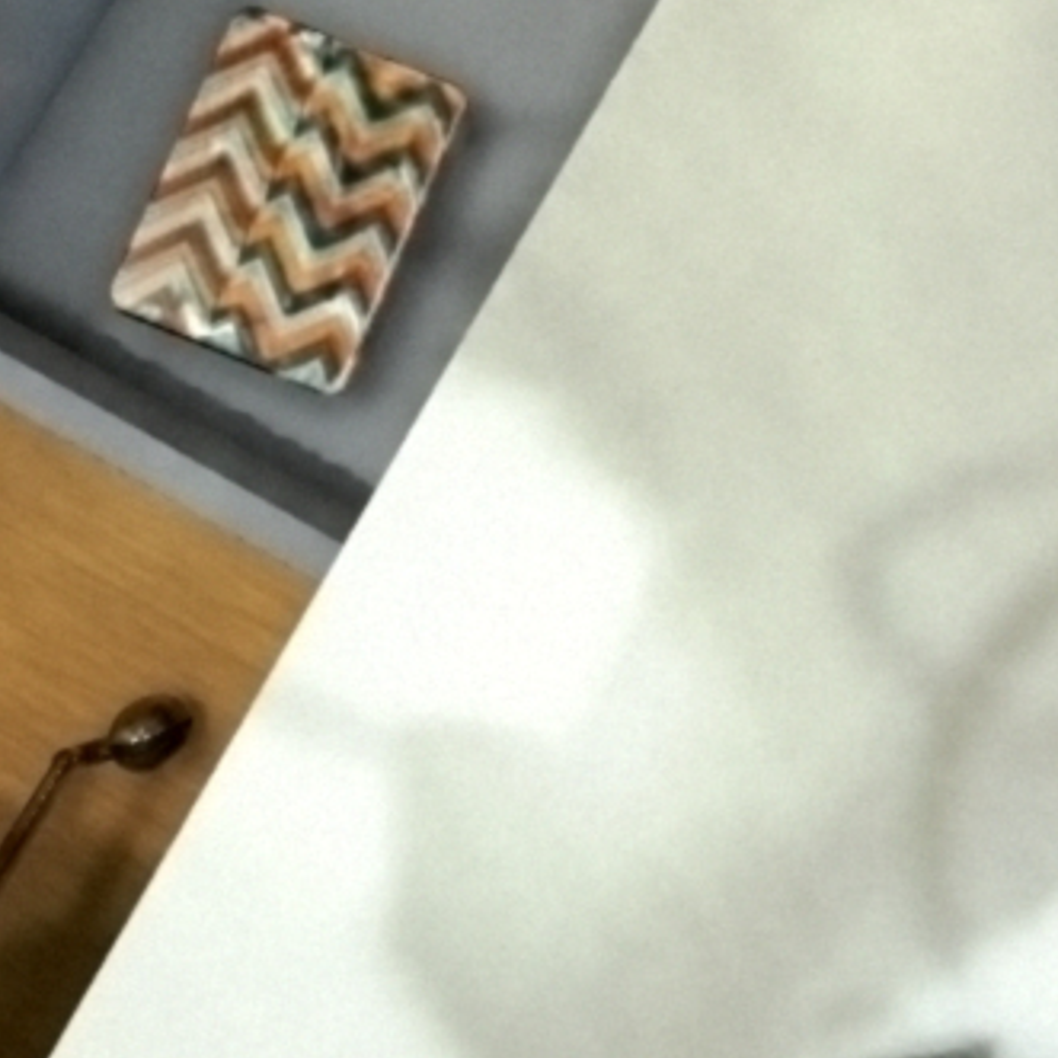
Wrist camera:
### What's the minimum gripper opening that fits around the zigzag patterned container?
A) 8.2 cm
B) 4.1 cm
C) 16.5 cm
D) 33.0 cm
A) 8.2 cm

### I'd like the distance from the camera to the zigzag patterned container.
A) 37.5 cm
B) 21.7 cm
A) 37.5 cm

